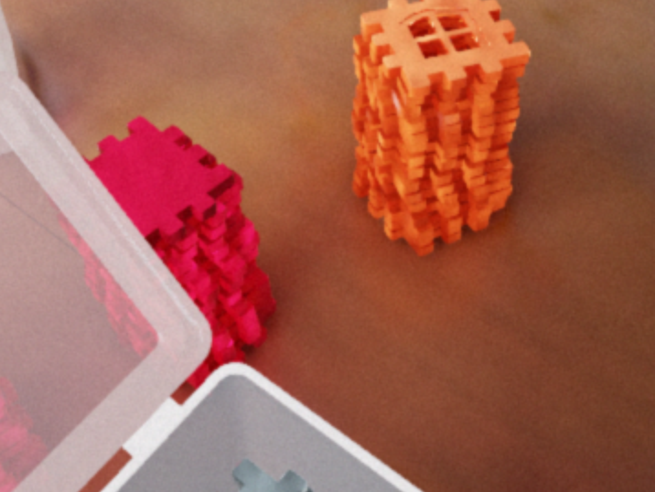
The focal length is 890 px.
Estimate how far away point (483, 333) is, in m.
0.358
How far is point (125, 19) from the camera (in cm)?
52.2
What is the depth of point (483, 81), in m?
0.338
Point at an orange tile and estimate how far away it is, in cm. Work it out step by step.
Position in the image: (489, 52)
Edge pixels: (375, 54), (511, 25)
Size in the image = √((511 − 375)² + (54 − 25)²) = 139 px
Physical size ≈ 5.4 cm
Depth = focal length × physical size ÷ size in the image = 890 × 5.4 ÷ 139 = 34.6 cm
